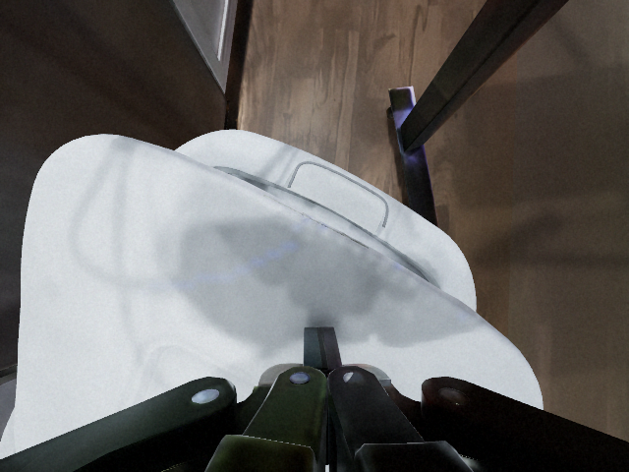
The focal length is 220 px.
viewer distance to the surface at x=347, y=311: 9.1 centimeters
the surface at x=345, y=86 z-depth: 80.2 centimeters
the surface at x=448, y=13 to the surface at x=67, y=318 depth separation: 70.9 centimeters
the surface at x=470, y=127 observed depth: 79.5 centimeters
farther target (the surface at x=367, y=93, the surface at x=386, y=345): The surface at x=367, y=93
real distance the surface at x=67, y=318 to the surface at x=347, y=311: 14.8 centimeters
